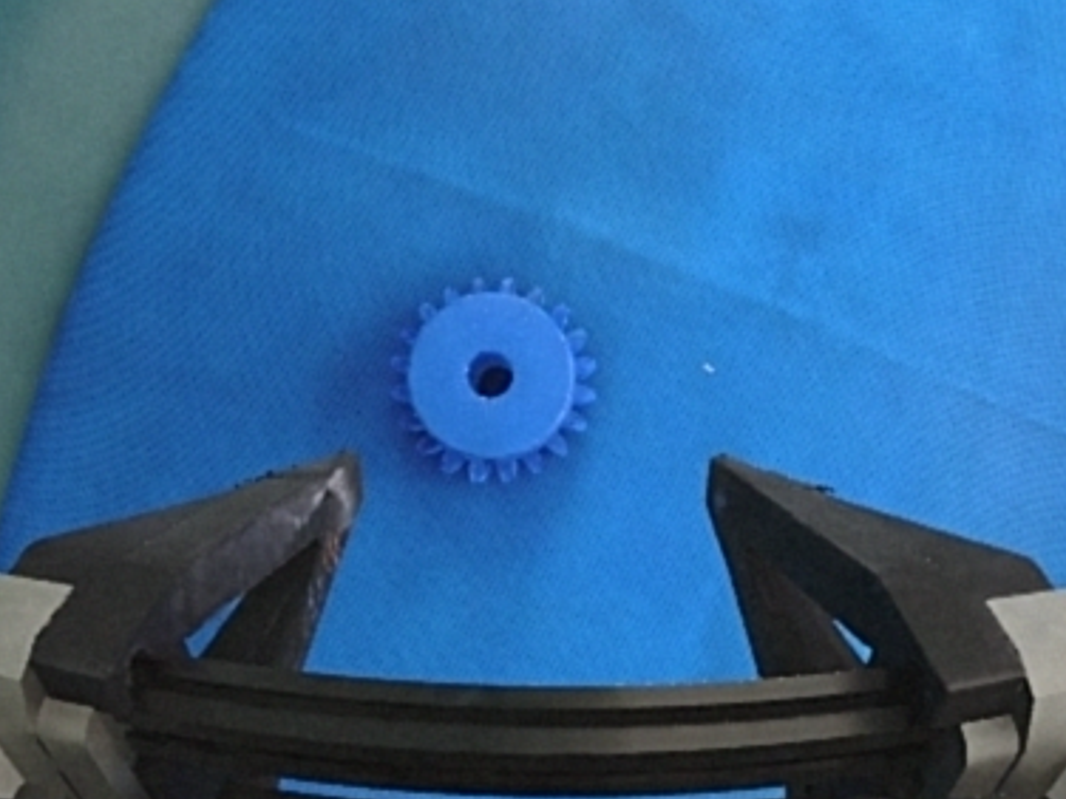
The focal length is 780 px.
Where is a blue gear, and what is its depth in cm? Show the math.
Position in the image: (435, 392)
Opposite edges: (405, 379), (578, 379)
Size in the image = 578 - 405 = 173 px
Actual size ≈ 5.1 cm
Distance = focal length × actual size / size in the image = 780 × 5.1 / 173 = 23.0 cm
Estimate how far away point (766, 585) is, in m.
0.132
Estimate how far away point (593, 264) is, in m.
0.282
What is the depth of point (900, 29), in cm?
30.1
